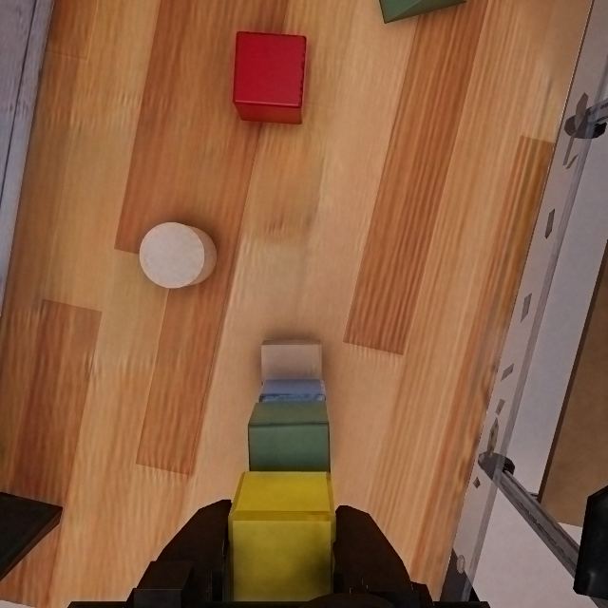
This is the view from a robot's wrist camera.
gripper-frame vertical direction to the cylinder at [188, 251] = up
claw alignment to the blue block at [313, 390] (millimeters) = right 10; up 29
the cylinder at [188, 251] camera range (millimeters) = 221
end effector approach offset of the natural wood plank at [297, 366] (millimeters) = 83
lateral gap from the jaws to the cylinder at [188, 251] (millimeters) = left 44
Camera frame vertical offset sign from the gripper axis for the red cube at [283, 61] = up
